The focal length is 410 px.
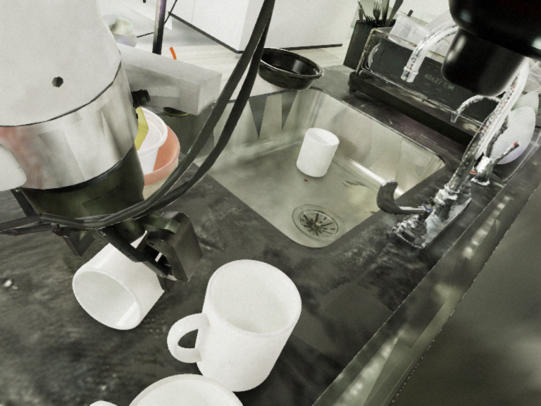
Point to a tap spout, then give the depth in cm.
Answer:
[471, 157], 59.6 cm

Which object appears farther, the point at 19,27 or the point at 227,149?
the point at 227,149

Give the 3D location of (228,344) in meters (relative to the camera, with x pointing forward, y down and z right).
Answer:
(0.312, 0.108, -0.032)

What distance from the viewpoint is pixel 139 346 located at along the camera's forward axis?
36.7cm

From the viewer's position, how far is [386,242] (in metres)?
0.59

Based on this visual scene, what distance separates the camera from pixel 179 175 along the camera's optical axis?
0.21 meters

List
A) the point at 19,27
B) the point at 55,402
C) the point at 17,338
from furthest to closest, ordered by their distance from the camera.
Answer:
the point at 17,338, the point at 55,402, the point at 19,27

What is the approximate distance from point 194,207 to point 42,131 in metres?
0.35

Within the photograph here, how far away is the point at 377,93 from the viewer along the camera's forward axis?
40.41 inches

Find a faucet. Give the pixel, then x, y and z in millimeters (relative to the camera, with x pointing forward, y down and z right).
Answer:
(487, 169), at (814, -67, 433)

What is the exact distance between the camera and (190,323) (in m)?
0.31

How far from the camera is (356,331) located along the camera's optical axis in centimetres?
44.5

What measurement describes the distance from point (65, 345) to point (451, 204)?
555mm

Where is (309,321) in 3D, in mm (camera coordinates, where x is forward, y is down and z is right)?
(439, 128, 42)

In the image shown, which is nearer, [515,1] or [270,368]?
[515,1]

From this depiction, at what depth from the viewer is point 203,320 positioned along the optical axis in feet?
1.04

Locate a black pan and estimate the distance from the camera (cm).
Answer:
(284, 68), 108.1 cm

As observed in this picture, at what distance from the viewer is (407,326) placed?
33.0cm

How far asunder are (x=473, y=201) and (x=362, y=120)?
1.128 ft

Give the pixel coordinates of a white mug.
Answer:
(249,338)

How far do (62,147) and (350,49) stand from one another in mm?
989
